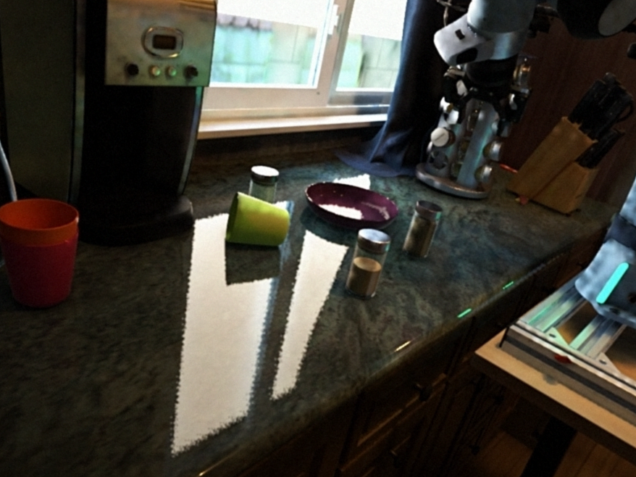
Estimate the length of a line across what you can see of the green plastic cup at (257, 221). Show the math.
Actual span ≈ 6.7 cm
Edges: (252, 244), (263, 201)
Span in the image = √((263 − 252)² + (244 − 201)²) = 44 px
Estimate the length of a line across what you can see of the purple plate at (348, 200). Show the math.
Actual span ≈ 18.2 cm
Edges: (305, 196), (396, 216)
Span in the image = √((396 − 305)² + (216 − 196)²) = 93 px
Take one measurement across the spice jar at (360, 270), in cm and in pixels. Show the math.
Actual span ≈ 4.4 cm
Edges: (350, 268), (380, 276)
Span in the image = √((380 − 350)² + (276 − 268)²) = 31 px
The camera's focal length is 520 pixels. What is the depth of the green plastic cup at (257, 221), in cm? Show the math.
Depth = focal length × actual span ÷ span in the image = 520 × 6.7 ÷ 44 = 79.2 cm
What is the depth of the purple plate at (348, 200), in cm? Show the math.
Depth = focal length × actual span ÷ span in the image = 520 × 18.2 ÷ 93 = 101.8 cm
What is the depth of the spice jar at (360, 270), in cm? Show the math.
Depth = focal length × actual span ÷ span in the image = 520 × 4.4 ÷ 31 = 73.8 cm
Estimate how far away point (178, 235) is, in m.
0.80
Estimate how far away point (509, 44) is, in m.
0.74
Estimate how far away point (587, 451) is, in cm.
192.3
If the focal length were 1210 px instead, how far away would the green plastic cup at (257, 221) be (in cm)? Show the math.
Depth = focal length × actual span ÷ span in the image = 1210 × 6.7 ÷ 44 = 184.2 cm
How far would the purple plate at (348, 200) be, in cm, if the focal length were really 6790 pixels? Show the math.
Depth = focal length × actual span ÷ span in the image = 6790 × 18.2 ÷ 93 = 1328.8 cm
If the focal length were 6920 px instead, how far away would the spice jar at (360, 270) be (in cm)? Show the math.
Depth = focal length × actual span ÷ span in the image = 6920 × 4.4 ÷ 31 = 982.2 cm
